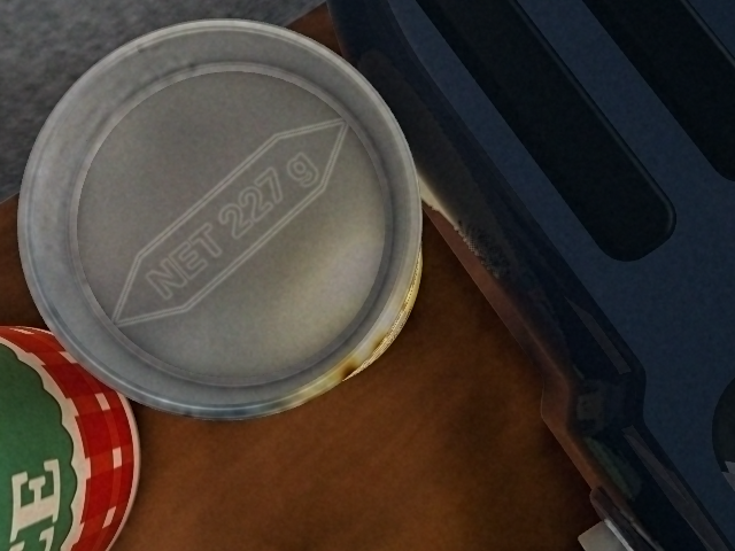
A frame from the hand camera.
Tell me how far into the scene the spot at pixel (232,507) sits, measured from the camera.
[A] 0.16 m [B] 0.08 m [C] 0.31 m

[A] 0.16 m

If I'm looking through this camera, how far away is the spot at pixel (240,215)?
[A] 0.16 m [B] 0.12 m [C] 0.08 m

[B] 0.12 m

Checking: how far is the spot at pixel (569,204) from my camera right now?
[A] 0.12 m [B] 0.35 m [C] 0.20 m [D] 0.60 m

[A] 0.12 m

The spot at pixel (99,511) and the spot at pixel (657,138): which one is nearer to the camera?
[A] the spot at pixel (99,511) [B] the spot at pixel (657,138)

[B] the spot at pixel (657,138)

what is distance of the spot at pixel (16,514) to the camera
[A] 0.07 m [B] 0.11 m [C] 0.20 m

[B] 0.11 m

